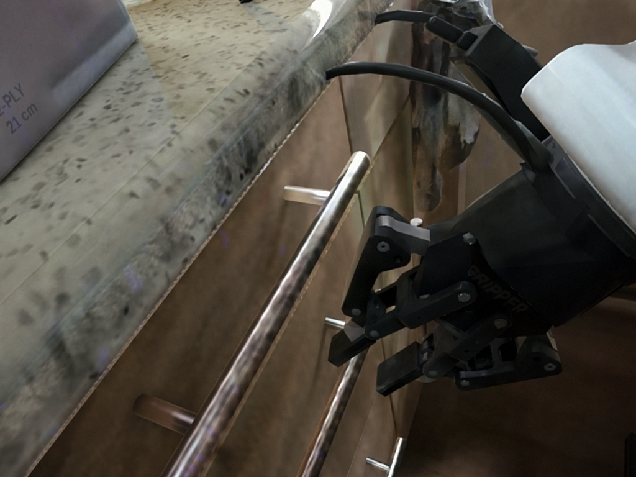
From where this photo was taken, how far away is pixel x=120, y=169 (mm)? Answer: Approximately 131 mm
Tell which is farther away: pixel x=567, y=423 or pixel x=576, y=27. Answer: Pixel x=567, y=423
I need to know: is pixel x=284, y=459 over 240 mm from the camera? Answer: Yes
